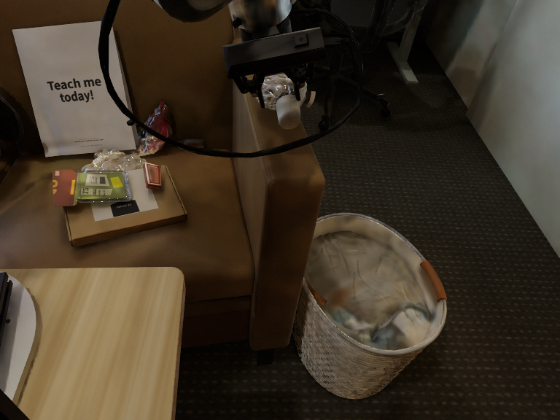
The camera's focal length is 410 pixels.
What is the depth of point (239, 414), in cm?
104.9
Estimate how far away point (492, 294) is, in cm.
140.8
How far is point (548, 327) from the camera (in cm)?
132.9
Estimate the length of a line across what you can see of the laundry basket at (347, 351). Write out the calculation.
True size ≈ 46.5 cm
Edge pixels: (351, 398), (391, 227)
Apparent size = √((391 - 351)² + (398 - 227)²) = 176 px
